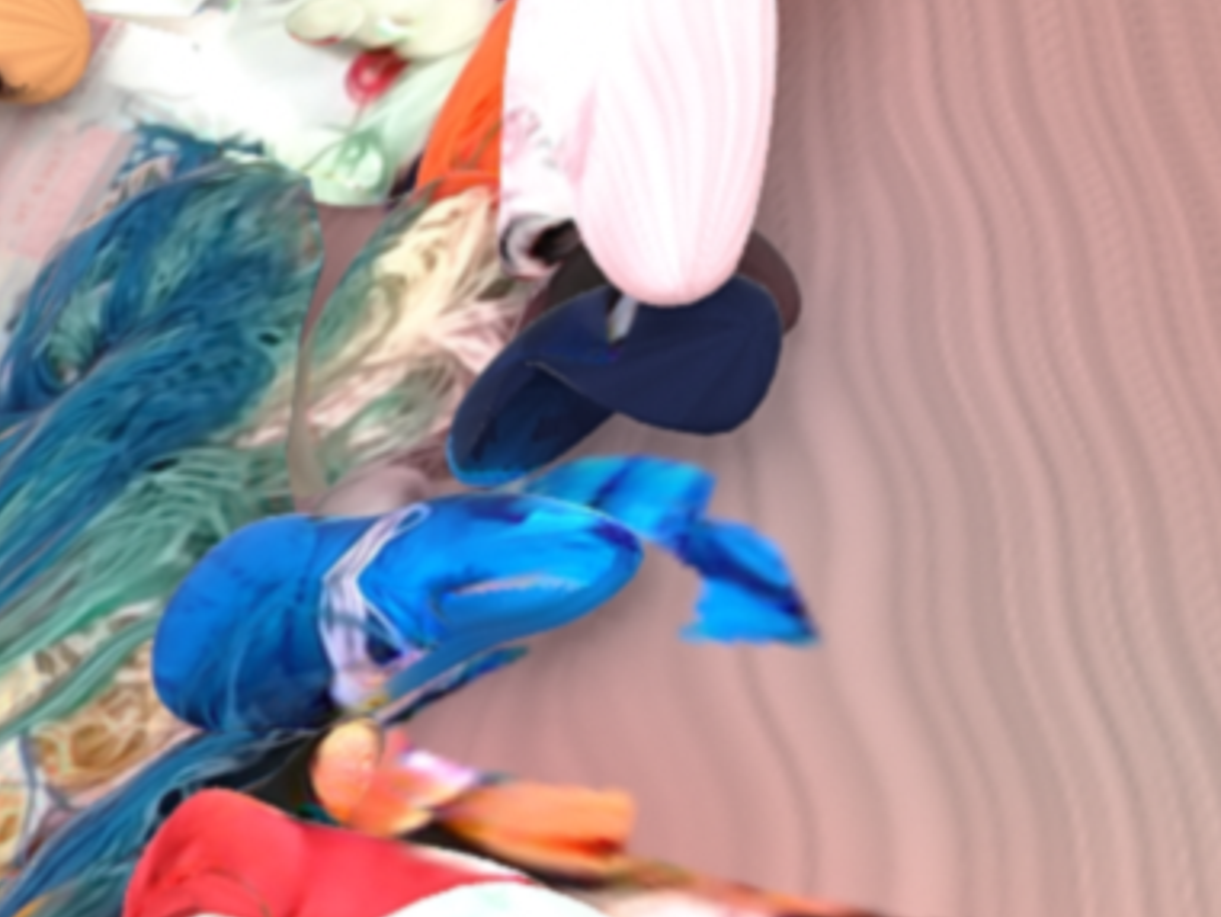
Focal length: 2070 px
Confirm or deny: the blue yarn skein at [283, 636] is wider than 90 millimetres.
No
Could you estimate how far the blue threads at [165, 421] is from the camera in millimetres?
Roughly 764 millimetres
How far do you reckon the blue threads at [165, 421] is from the blue yarn skein at [283, 636] in millimetres?
Roughly 176 millimetres
